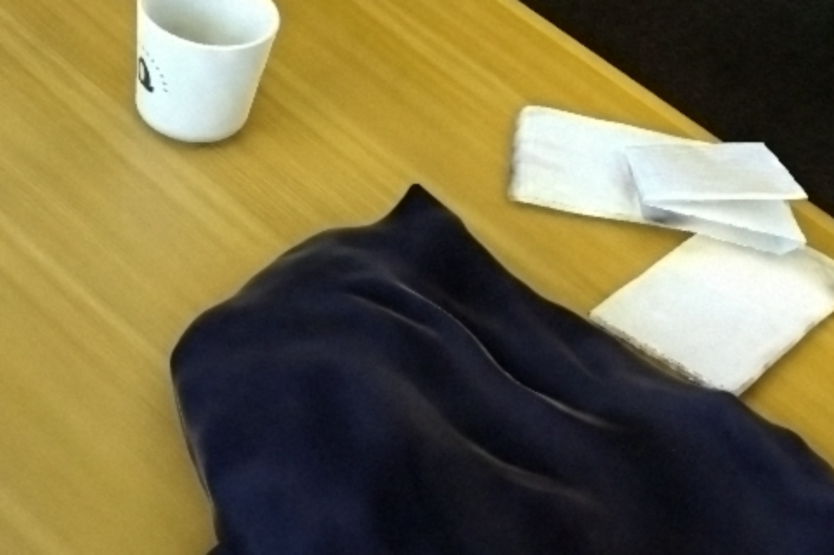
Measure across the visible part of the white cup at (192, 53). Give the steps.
Real size ≈ 8.7 cm
Opposite edges: (137, 34), (259, 77)
Size in the image = √((259 − 137)² + (77 − 34)²) = 129 px
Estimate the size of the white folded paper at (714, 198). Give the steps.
Real size ≈ 11.2 cm
Opposite edges: (638, 198), (797, 198)
Size in the image = 797 − 638 = 159 px
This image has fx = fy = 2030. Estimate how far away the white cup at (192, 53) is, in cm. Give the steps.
Depth = focal length × real size / size in the image = 2030 × 8.7 / 129 = 136.9 cm
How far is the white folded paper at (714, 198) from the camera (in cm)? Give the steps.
Depth = focal length × real size / size in the image = 2030 × 11.2 / 159 = 143.0 cm
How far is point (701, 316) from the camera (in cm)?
136.9
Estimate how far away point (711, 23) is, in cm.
321.0
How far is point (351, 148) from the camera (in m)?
1.440
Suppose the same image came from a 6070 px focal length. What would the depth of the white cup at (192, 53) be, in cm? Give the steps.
Depth = focal length × real size / size in the image = 6070 × 8.7 / 129 = 409.4 cm
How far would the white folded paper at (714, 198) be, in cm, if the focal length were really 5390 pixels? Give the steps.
Depth = focal length × real size / size in the image = 5390 × 11.2 / 159 = 379.7 cm
